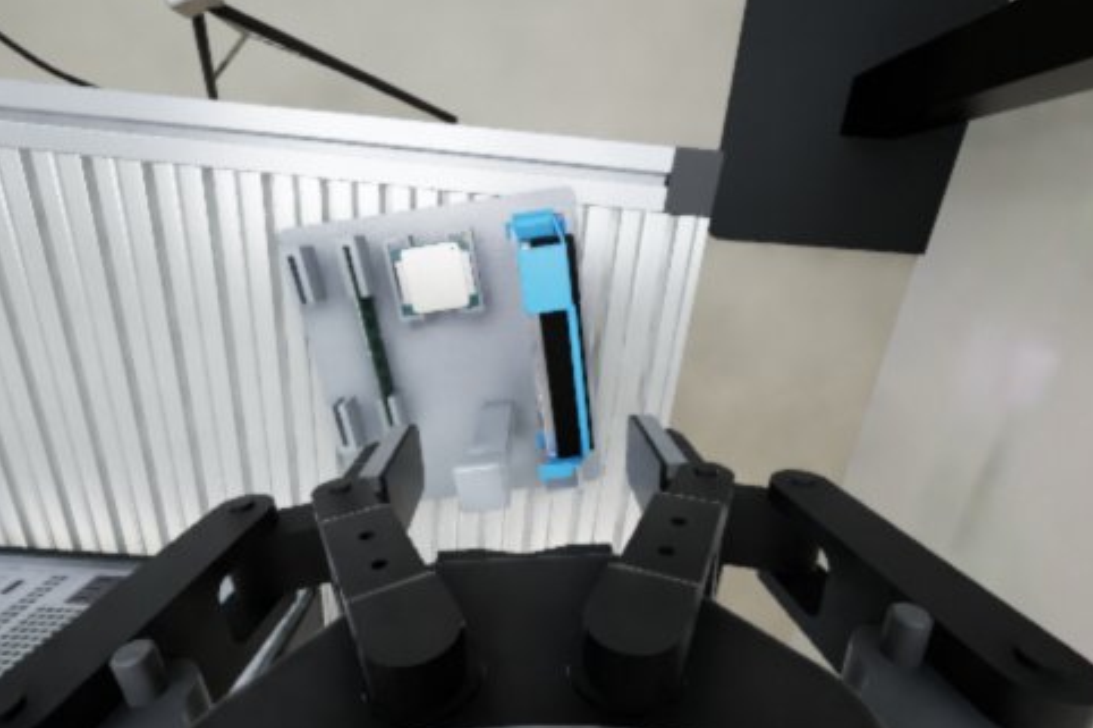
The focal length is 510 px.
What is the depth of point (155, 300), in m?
0.375
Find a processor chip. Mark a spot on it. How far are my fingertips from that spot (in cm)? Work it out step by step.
Where the fingertips would meet: pixel (524, 450), depth ≈ 15.5 cm
Processor chip: pixel (438, 282), depth ≈ 34.7 cm
Ahead = object depth - fingertip depth = 34.7 - 15.5 = 19.2 cm
Right of the fingertips ≈ -6.3 cm
Down from the fingertips ≈ -10.7 cm
Total distance = √(ahead² + right² + down²) = √(19.2² + (-6.3)² + (-10.7)²) = 22.9 cm
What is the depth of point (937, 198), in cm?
107.5
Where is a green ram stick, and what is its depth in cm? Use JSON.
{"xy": [375, 341], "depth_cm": 36.2}
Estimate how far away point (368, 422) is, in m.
0.404
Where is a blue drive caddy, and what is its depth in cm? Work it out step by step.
Location: (554, 309)
Edges: (536, 211), (573, 467)
Span in pixels = √((573 - 536)² + (467 - 211)²) = 259 px
Physical span ≈ 11.7 cm
Distance = focal length × physical span / span in pixels = 510 × 11.7 / 259 = 23.0 cm
